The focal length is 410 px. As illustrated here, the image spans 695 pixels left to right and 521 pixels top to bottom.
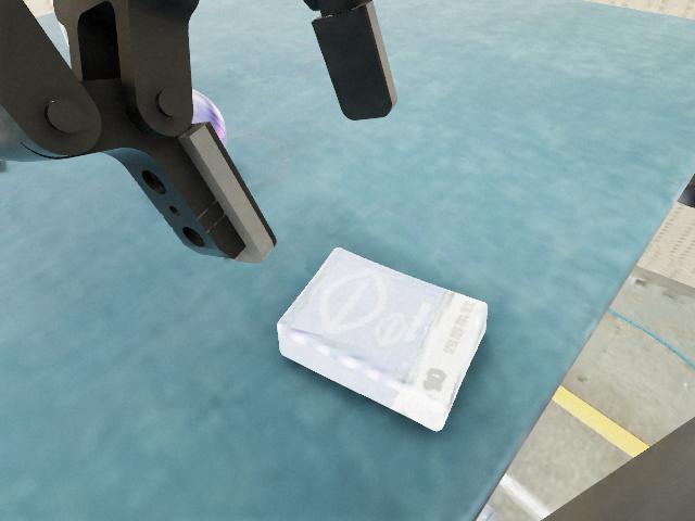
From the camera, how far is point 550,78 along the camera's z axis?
34.1 centimetres

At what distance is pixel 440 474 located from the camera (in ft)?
0.470

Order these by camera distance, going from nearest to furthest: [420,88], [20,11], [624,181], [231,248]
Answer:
[20,11] < [231,248] < [624,181] < [420,88]

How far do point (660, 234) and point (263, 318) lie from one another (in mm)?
1157

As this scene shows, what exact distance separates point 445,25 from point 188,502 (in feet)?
1.545

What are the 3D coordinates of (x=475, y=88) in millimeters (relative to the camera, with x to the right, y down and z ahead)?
(105, -141, 335)

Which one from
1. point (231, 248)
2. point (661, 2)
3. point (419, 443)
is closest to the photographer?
point (231, 248)

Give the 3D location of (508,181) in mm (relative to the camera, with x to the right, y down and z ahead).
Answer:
(99, -48, 251)

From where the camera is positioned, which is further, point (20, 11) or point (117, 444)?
point (117, 444)

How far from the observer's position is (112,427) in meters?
0.160

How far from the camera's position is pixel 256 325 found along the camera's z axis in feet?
0.621

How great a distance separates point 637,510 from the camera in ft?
0.735

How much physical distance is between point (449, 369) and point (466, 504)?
44mm

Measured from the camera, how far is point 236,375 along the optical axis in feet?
0.567

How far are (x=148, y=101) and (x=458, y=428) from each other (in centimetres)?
14.4

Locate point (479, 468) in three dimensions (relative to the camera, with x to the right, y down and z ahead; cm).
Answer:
(4.6, 7.3, 14.4)

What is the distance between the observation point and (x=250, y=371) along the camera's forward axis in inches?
6.83

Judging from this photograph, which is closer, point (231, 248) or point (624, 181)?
point (231, 248)

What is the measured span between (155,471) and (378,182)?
7.40 inches

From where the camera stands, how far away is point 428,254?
214mm

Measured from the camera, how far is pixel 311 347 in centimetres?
15.8

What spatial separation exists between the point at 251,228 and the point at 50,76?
0.049m
